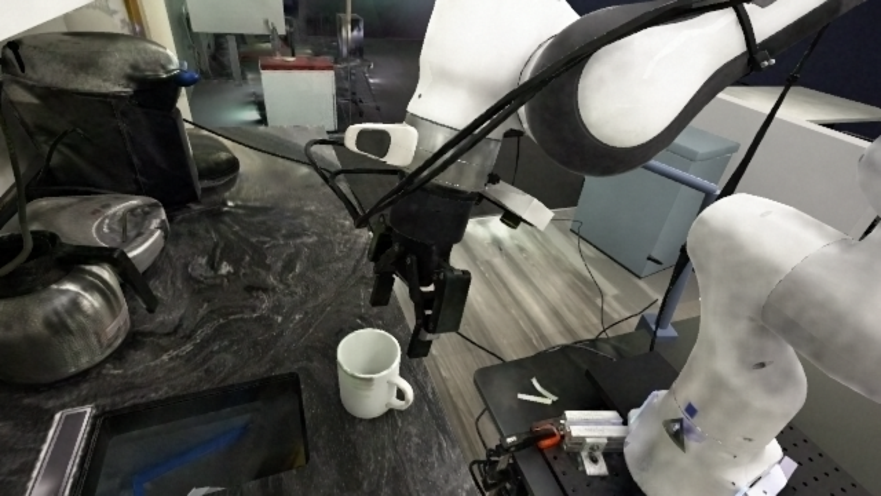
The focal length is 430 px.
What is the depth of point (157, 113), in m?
0.846
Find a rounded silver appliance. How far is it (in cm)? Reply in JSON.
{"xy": [57, 343], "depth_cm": 53.4}
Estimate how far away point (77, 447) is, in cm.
50.0
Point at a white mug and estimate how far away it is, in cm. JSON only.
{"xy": [362, 353], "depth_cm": 59.2}
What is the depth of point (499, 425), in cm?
71.4
